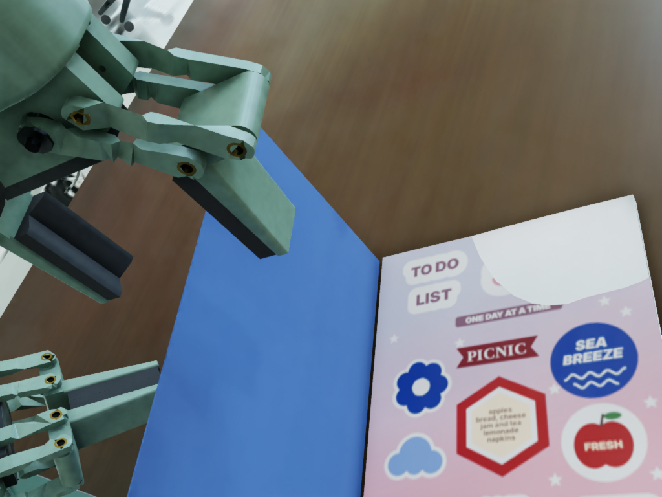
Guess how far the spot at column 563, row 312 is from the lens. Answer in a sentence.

Measured from the camera, the spot at column 563, row 312 is 34.8 cm away.

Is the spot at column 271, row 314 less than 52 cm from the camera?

Yes.

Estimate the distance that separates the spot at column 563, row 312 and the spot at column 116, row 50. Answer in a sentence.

The vector from the spot at column 563, row 312 to the spot at column 116, row 50 has a length of 25.0 cm.

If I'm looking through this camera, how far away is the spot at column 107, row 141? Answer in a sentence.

In camera coordinates, the spot at column 107, row 141 has a depth of 20.3 cm.

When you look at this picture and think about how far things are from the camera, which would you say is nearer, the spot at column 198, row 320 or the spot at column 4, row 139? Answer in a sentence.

The nearer to the camera, of the spot at column 198, row 320 and the spot at column 4, row 139, is the spot at column 4, row 139.

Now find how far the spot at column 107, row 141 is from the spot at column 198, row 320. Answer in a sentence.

The estimated distance from the spot at column 107, row 141 to the spot at column 198, row 320 is 9.7 cm.

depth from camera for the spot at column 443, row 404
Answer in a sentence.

In this image, the depth of the spot at column 443, row 404 is roughly 35.5 cm.

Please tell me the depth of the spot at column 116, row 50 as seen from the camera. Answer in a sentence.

The spot at column 116, row 50 sits 20.4 cm from the camera.

